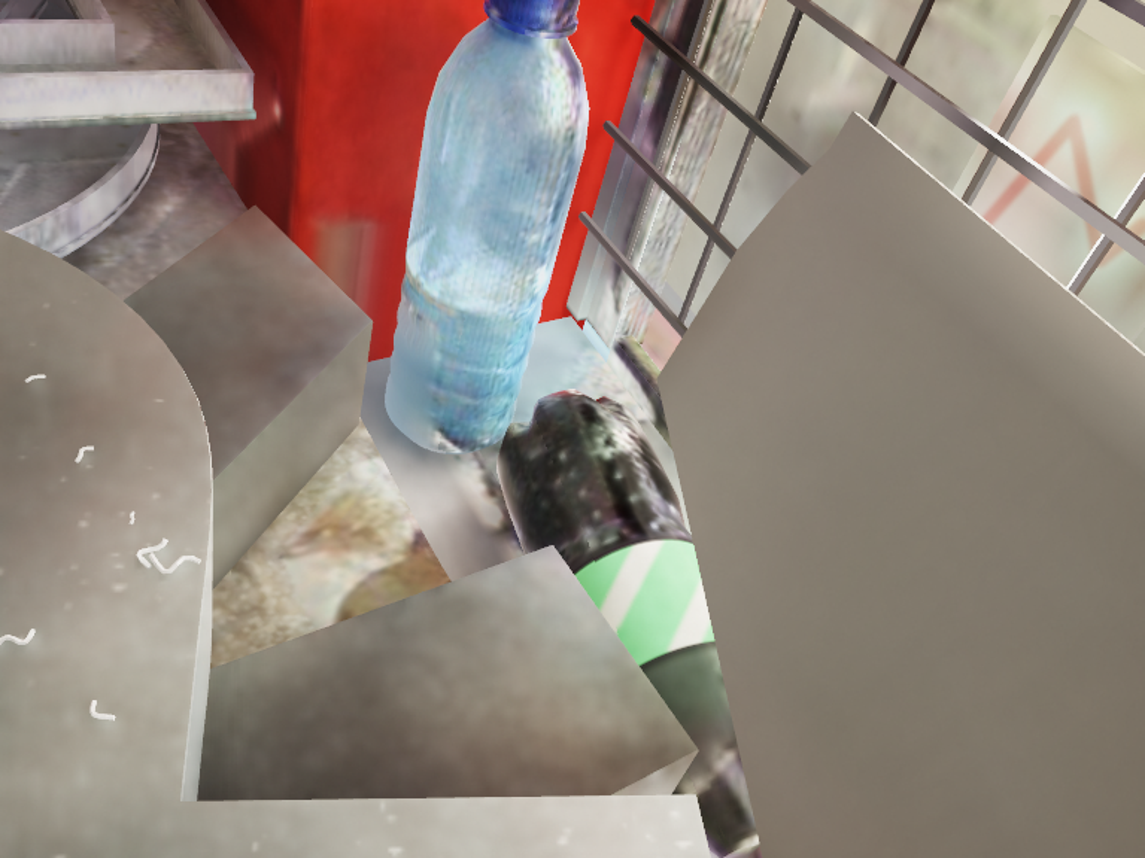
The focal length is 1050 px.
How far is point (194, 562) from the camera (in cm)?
21.1
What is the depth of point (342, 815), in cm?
18.2
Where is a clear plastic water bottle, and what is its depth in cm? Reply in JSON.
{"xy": [498, 133], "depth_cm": 36.3}
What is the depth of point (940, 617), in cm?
23.2
